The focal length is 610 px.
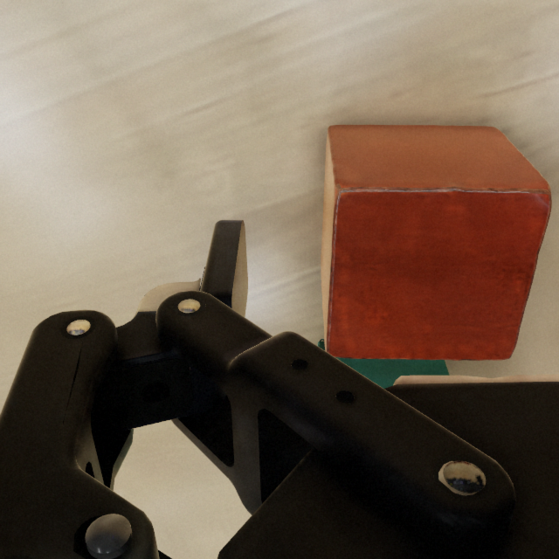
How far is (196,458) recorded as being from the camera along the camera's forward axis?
10.10 inches

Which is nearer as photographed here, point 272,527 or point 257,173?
point 272,527

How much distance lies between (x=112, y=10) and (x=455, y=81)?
99 millimetres

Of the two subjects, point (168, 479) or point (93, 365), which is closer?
point (93, 365)

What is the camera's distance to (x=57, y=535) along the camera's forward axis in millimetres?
68

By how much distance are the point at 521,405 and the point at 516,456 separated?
0.01 meters

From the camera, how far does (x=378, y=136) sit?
0.17m

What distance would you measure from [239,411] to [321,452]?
0.062ft

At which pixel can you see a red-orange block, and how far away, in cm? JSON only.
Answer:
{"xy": [441, 248], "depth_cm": 14.6}

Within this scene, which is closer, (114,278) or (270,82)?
(270,82)

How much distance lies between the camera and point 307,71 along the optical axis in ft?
0.57

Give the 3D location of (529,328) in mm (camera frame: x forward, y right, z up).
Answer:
(219, 90, -18)

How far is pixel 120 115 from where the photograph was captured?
183mm

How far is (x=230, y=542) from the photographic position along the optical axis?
7.2 cm

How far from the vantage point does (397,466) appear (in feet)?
0.23

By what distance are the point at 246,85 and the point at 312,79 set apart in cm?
1.9

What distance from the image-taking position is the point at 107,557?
2.57 inches

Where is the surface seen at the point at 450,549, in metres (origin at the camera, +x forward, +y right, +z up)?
(0.069, 0.019, -0.031)
